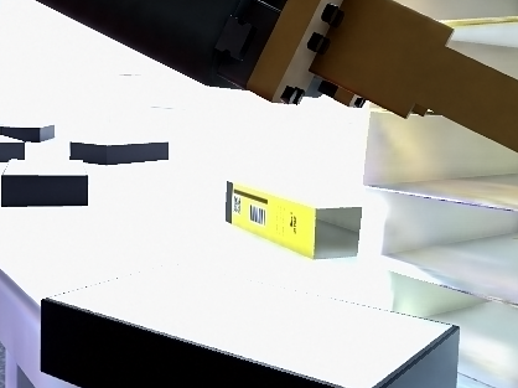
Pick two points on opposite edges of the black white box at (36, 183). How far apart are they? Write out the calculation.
True size ≈ 9.9 cm
Edges: (1, 183), (88, 183)
Size in pixels = 88 − 1 = 87 px
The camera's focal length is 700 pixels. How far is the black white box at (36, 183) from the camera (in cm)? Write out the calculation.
Depth = focal length × true size ÷ size in pixels = 700 × 9.9 ÷ 87 = 79.7 cm
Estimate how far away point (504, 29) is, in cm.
36.2
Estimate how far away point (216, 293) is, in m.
0.363
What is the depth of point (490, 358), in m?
0.383
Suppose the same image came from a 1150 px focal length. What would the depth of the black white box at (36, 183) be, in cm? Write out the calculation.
Depth = focal length × true size ÷ size in pixels = 1150 × 9.9 ÷ 87 = 130.9 cm
